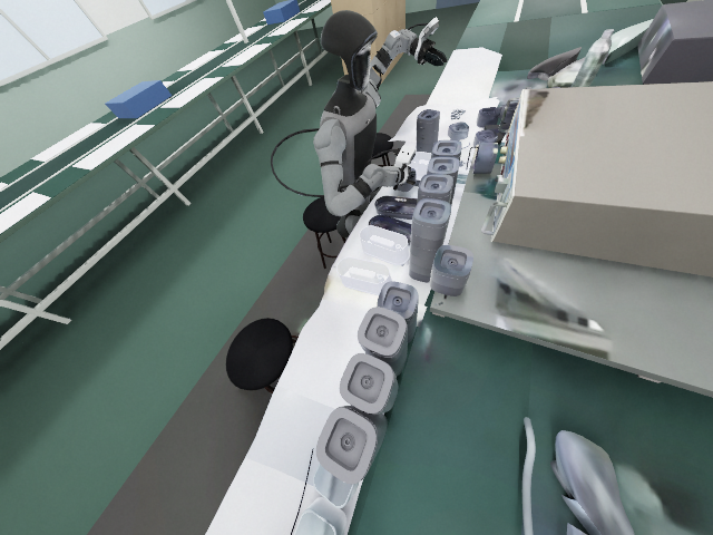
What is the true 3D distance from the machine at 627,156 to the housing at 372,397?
~27.0 inches

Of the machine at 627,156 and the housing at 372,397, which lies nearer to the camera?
The housing

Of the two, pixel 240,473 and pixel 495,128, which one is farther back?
Pixel 495,128

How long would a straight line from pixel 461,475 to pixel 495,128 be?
~49.0 inches

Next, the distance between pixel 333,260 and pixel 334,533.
~57.9 inches

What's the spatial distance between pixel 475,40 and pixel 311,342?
~90.4 inches

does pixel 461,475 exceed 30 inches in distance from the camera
No

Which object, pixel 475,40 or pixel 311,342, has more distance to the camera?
Pixel 475,40

